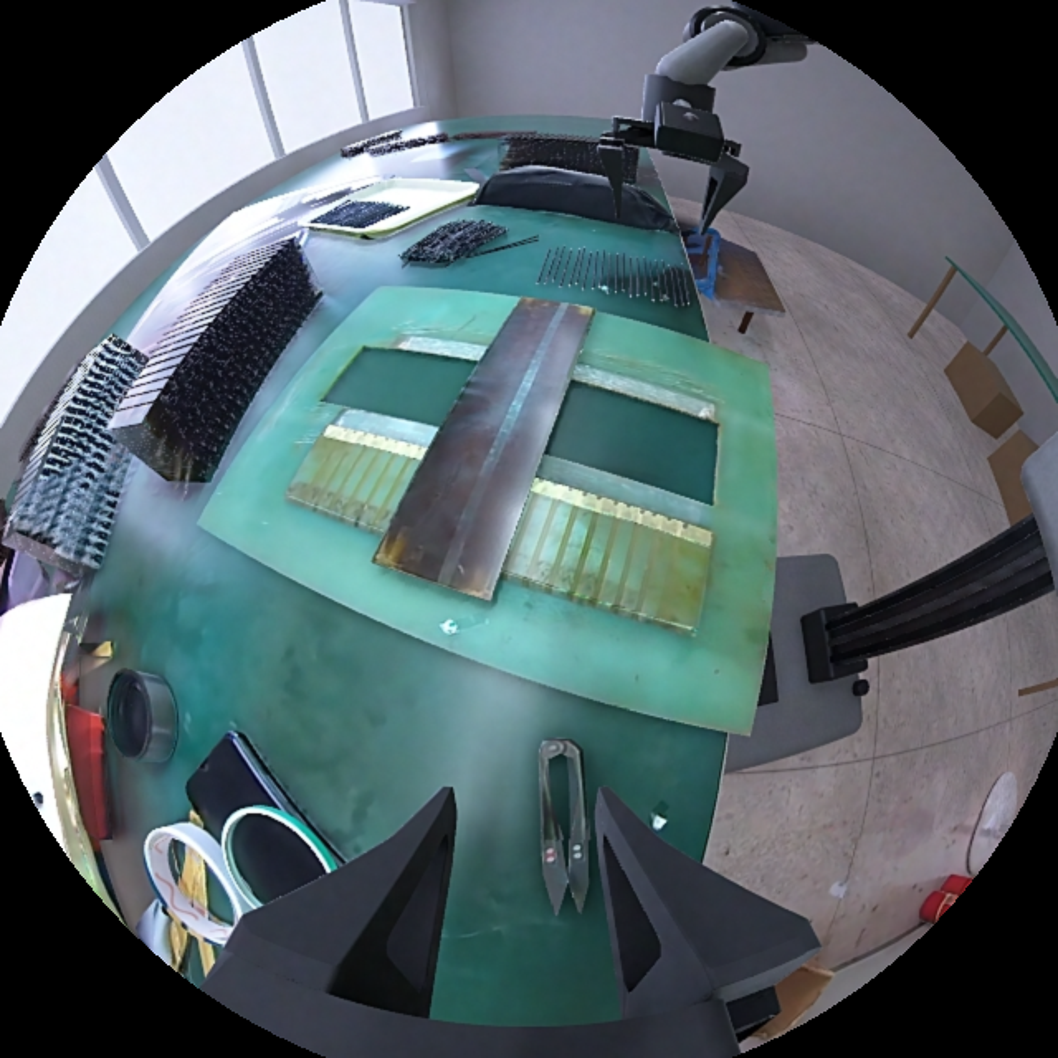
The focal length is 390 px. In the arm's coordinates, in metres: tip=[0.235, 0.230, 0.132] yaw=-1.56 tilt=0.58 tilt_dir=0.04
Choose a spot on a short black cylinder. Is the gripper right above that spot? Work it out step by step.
Short black cylinder: pixel (147, 736)
Spot straight below the gripper: (530, 761)
Gap right in the picture ≈ -0.242 m
Gap up in the picture ≈ -0.028 m, ignoring height (the point only appears above the landing spot because of the viewpoint)
Picture right, in the arm's axes = (cos(yaw), sin(yaw)) = (cos(-1.56), sin(-1.56)) = (0.011, -1.000)
Picture up, in the arm's axes = (-sin(yaw), cos(yaw)) = (1.000, 0.011)
Move = gap right · picture right + gap up · picture up = -0.242 · (0.011, -1.000) + (-0.028) · (1.000, 0.011) = (-0.031, 0.242) m
New position = tip + move = (0.235, 0.230) + (-0.031, 0.242) = (0.204, 0.472) m
Length of the move = √((-0.031)² + 0.242²) = 0.244 m
Lined up (within 0.02 m)? 0.244 ≥ 0.02, so no
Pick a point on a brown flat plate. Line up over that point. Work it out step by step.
Brown flat plate: pixel (478, 457)
Spot straight below the gripper: (530, 761)
Gap right in the picture ≈ -0.030 m
Gap up in the picture ≈ 0.169 m
Picture right, in the arm's axes = (cos(yaw), sin(yaw)) = (cos(-1.56), sin(-1.56)) = (0.011, -1.000)
Picture up, in the arm's axes = (-sin(yaw), cos(yaw)) = (1.000, 0.011)
Move = gap right · picture right + gap up · picture up = -0.030 · (0.011, -1.000) + 0.169 · (1.000, 0.011) = (0.169, 0.032) m
New position = tip + move = (0.235, 0.230) + (0.169, 0.032) = (0.404, 0.262) m
Length of the move = √(0.169² + 0.032²) = 0.172 m
Lined up to begin with (within 0.02 m)? 0.172 ≥ 0.02, so no
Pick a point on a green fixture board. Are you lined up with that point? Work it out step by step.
Green fixture board: pixel (665, 584)
Spot straight below the gripper: (530, 761)
Gap right in the picture ≈ 0.073 m
Gap up in the picture ≈ 0.090 m
Picture right, in the arm's axes = (cos(yaw), sin(yaw)) = (cos(-1.56), sin(-1.56)) = (0.011, -1.000)
Picture up, in the arm's axes = (-sin(yaw), cos(yaw)) = (1.000, 0.011)
Move = gap right · picture right + gap up · picture up = 0.073 · (0.011, -1.000) + 0.090 · (1.000, 0.011) = (0.091, -0.072) m
New position = tip + move = (0.235, 0.230) + (0.091, -0.072) = (0.326, 0.158) m
Length of the move = √(0.091² + (-0.072)²) = 0.116 m
Lined up (within 0.02 m)? 0.116 ≥ 0.02, so no
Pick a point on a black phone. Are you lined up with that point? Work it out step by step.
Black phone: pixel (252, 784)
Spot straight below the gripper: (530, 761)
Gap right in the picture ≈ -0.156 m
Gap up in the picture ≈ -0.035 m
Picture right, in the arm's axes = (cos(yaw), sin(yaw)) = (cos(-1.56), sin(-1.56)) = (0.011, -1.000)
Picture up, in the arm's axes = (-sin(yaw), cos(yaw)) = (1.000, 0.011)
Move = gap right · picture right + gap up · picture up = -0.156 · (0.011, -1.000) + (-0.035) · (1.000, 0.011) = (-0.037, 0.156) m
New position = tip + move = (0.235, 0.230) + (-0.037, 0.156) = (0.198, 0.386) m
Length of the move = √((-0.037)² + 0.156²) = 0.160 m
Lined up (within 0.02 m)? 0.160 ≥ 0.02, so no
